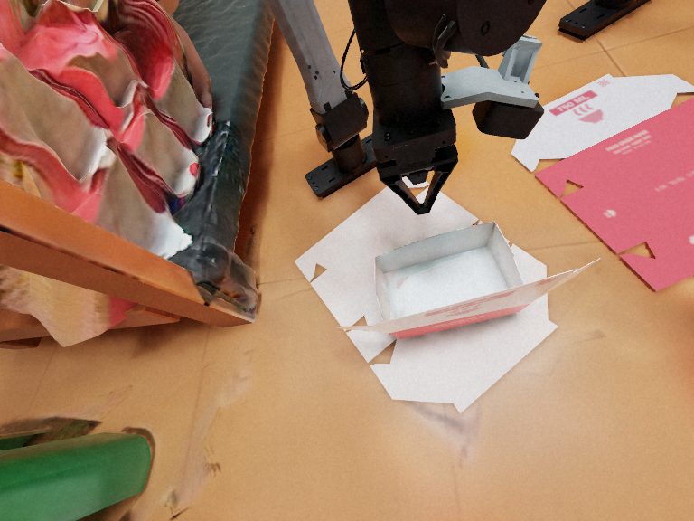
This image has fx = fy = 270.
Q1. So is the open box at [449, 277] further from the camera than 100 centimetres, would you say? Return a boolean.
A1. False

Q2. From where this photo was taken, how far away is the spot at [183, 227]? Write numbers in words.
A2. Forty-one centimetres.

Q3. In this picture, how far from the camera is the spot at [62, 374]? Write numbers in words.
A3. Fifty-six centimetres.

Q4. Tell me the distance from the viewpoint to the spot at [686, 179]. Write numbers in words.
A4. Thirty-nine centimetres.

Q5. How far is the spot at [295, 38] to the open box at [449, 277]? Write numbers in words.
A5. Thirty-nine centimetres.

